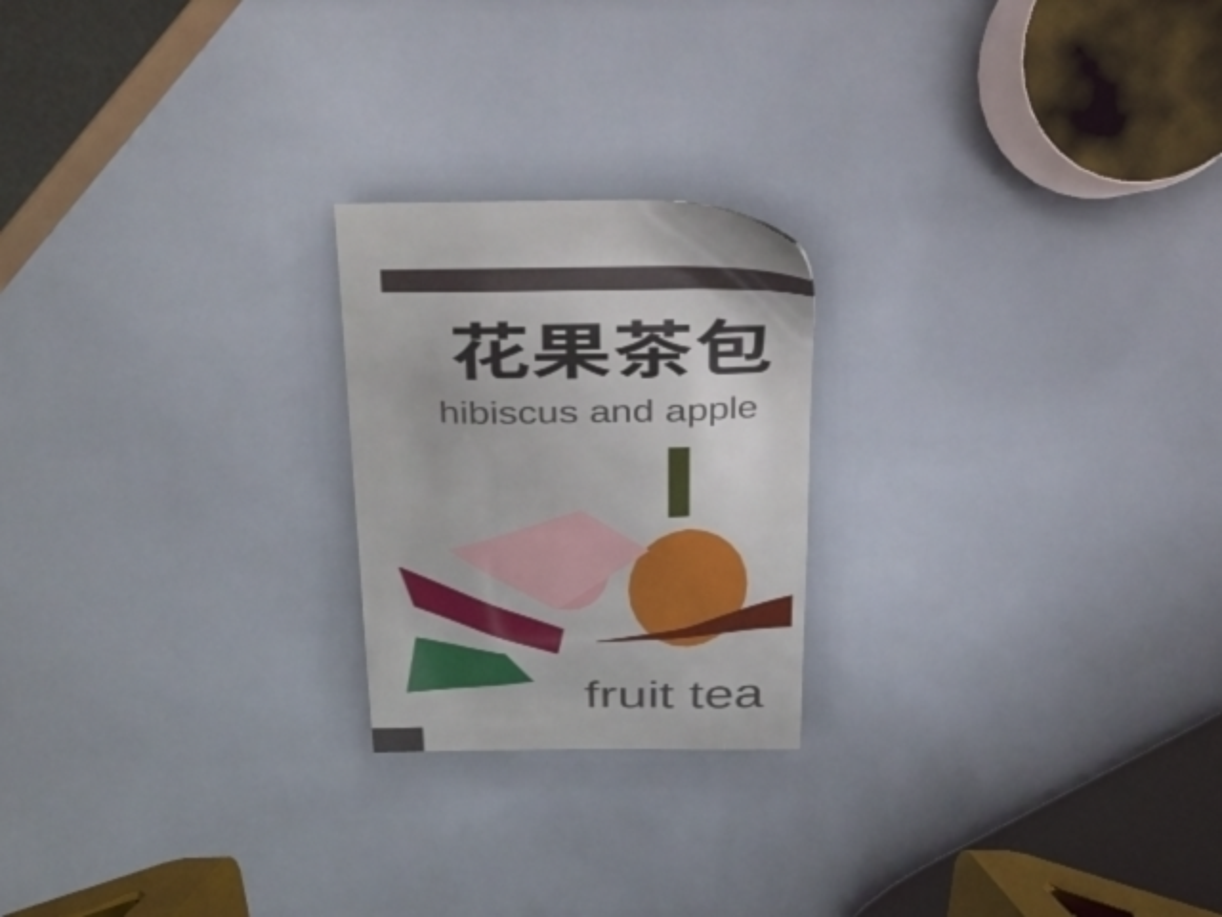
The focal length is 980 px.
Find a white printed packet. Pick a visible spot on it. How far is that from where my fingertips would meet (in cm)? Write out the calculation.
Where the fingertips would meet: pixel (600, 887), depth: about 8.9 cm
White printed packet: pixel (560, 405), depth: about 14.4 cm
Ahead = object depth - fingertip depth = 14.4 - 8.9 = 5.5 cm
Right of the fingertips: about -0.6 cm
Down from the fingertips: about -4.7 cm
Straight-line distance = sqrt(ahead^2 + right^2 + down^2) = sqrt(5.5^2 + (-0.6)^2 + (-4.7)^2) = 7.3 cm
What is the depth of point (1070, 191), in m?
0.139
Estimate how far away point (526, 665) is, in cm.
15.4
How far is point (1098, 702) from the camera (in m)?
0.161
